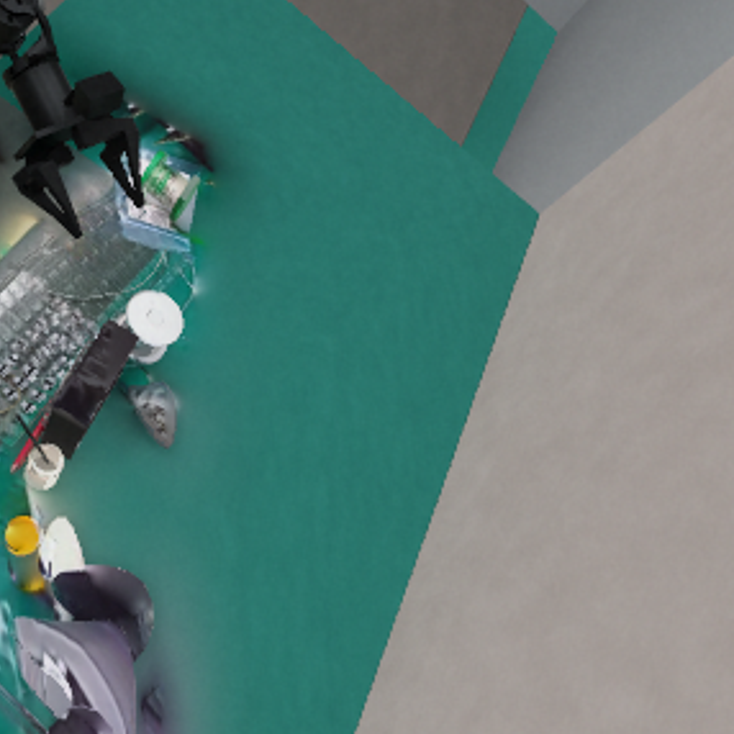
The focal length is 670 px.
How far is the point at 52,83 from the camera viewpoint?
688mm

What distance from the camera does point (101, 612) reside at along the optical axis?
0.638m

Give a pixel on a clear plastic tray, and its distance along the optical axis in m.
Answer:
[16,314], 0.749 m

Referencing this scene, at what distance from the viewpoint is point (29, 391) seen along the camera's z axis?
714mm

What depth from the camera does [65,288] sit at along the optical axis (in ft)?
2.620

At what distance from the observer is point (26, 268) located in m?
0.781

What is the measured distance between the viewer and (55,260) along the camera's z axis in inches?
31.76

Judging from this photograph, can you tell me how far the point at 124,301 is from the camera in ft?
2.752

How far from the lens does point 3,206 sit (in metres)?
0.805
